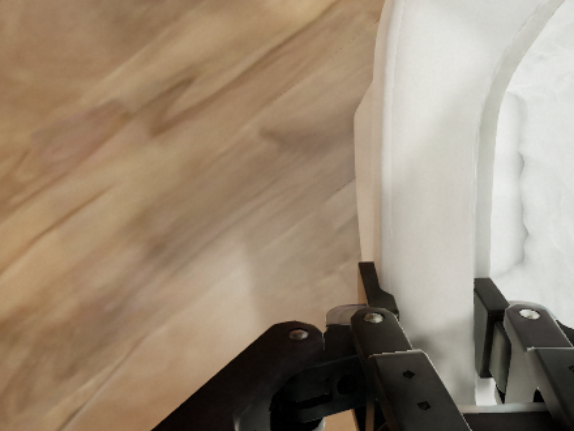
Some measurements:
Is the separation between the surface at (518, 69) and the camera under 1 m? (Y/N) Y
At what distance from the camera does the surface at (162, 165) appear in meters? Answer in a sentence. Seen from the camera, the surface at (162, 165) lies at a depth of 0.730 m.
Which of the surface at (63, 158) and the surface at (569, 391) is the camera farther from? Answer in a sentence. Between the surface at (63, 158) and the surface at (569, 391), the object deeper in the scene is the surface at (63, 158).
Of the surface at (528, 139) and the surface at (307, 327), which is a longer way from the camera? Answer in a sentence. From the camera's viewpoint, the farther of the surface at (528, 139) and the surface at (307, 327) is the surface at (528, 139).
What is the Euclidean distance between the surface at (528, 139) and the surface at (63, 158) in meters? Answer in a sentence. The surface at (528, 139) and the surface at (63, 158) sit about 0.619 m from each other.
